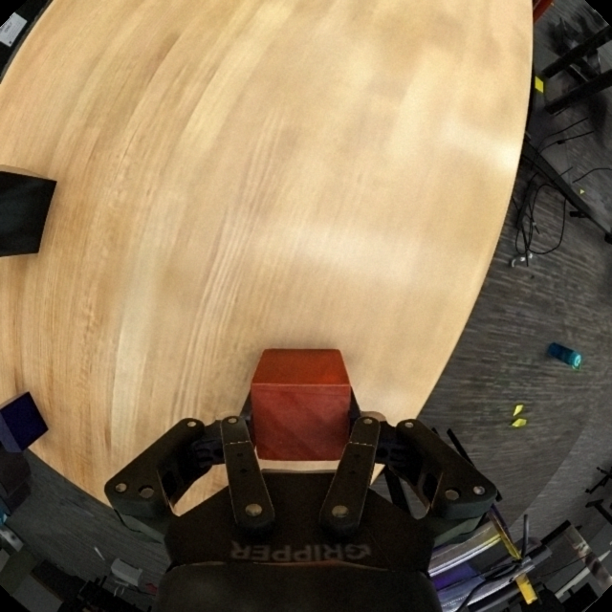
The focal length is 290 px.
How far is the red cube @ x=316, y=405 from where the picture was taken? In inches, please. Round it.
5
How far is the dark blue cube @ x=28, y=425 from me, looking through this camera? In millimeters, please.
181
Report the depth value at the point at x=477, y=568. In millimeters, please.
264
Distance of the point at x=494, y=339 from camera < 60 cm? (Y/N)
N
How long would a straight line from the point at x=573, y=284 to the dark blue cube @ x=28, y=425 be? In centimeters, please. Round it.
215
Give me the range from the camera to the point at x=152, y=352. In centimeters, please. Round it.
19
